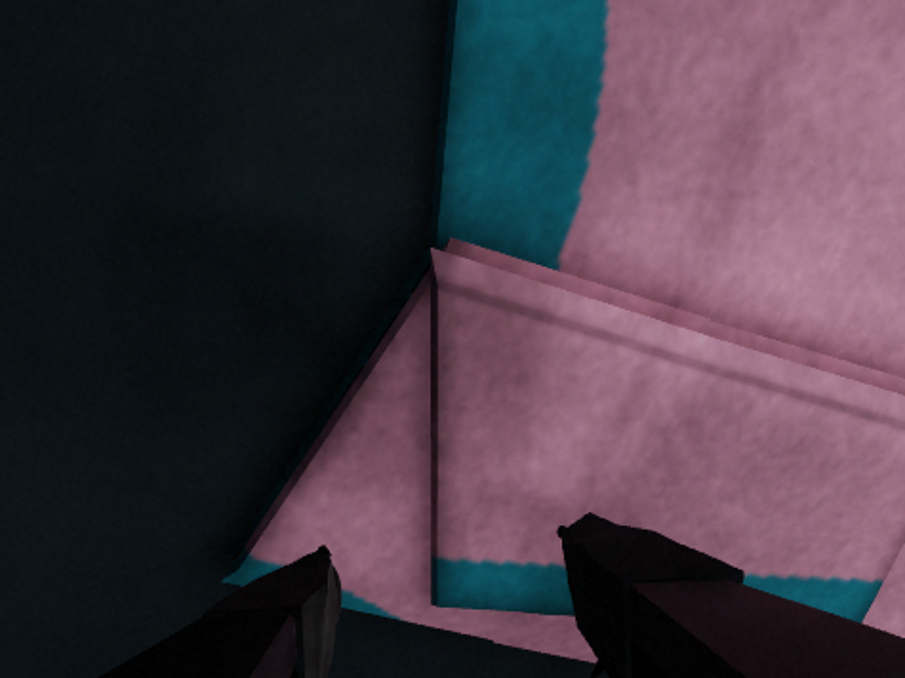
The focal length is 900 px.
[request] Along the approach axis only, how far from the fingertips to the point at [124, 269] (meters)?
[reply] approx. 0.047 m
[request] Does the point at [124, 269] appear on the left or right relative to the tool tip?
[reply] left
